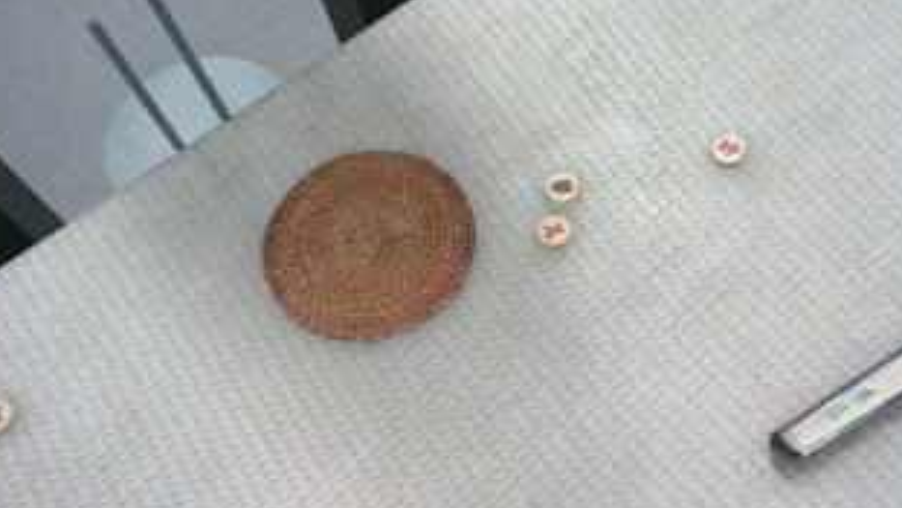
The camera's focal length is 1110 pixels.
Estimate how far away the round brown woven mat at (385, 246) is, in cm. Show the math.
True size ≈ 15.9 cm
Edge pixels: (261, 246), (475, 246)
Apparent size = 475 - 261 = 214 px
Depth = focal length * true size / apparent size = 1110 * 15.9 / 214 = 82.5 cm
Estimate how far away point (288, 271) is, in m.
0.810
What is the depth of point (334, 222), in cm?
82.6
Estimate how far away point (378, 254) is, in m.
0.812
